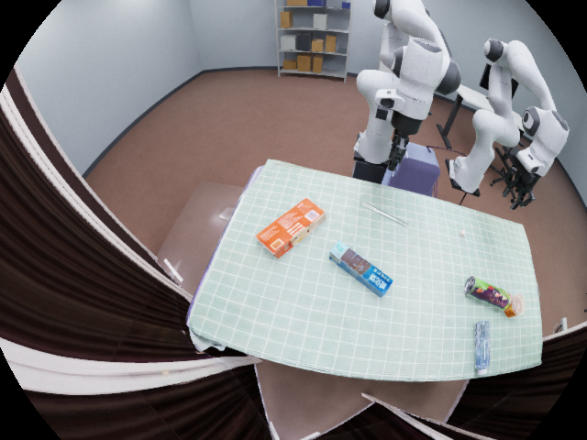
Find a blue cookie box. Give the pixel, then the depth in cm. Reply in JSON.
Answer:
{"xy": [380, 282], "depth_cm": 56.4}

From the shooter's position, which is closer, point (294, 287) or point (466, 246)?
point (294, 287)

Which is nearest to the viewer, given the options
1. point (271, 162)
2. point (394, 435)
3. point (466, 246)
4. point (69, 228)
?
point (69, 228)

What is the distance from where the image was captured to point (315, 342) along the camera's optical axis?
520mm

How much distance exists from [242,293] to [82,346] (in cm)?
45.6

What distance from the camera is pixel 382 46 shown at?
1.936ft

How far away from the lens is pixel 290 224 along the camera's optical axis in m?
0.684

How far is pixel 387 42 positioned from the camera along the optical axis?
1.860 feet

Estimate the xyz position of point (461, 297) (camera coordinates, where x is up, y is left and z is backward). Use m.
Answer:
(-0.260, -0.564, -0.555)

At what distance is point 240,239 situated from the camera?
27.72 inches

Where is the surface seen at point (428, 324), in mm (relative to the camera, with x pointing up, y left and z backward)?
(-312, -406, -523)

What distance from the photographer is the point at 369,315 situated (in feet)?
1.828

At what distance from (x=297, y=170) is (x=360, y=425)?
43.90 inches

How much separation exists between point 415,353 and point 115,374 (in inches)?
27.12

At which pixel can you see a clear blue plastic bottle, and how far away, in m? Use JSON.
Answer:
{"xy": [483, 350], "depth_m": 0.404}

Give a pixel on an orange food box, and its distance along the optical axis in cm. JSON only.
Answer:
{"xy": [282, 233], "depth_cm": 66.5}

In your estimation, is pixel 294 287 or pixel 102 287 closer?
pixel 102 287

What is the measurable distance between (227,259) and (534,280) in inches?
51.83

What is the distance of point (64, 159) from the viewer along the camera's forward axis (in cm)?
58.7

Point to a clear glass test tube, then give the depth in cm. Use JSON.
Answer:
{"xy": [383, 214], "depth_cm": 73.3}

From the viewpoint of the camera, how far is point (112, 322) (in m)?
0.291

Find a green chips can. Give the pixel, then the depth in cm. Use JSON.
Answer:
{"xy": [497, 298], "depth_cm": 48.0}
